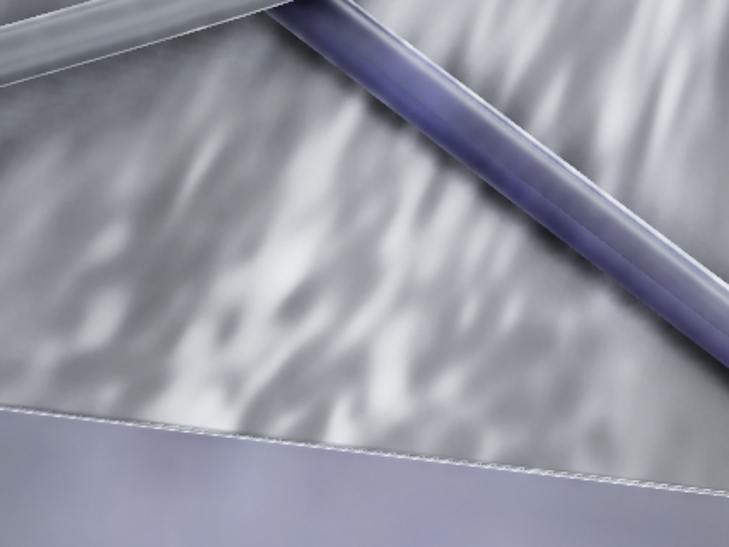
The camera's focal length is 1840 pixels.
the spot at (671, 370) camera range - 9.6 inches
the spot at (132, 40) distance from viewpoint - 9.7 inches
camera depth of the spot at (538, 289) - 9.8 inches
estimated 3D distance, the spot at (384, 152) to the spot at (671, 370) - 2.0 inches
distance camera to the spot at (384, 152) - 10.1 inches
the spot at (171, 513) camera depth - 9.6 inches
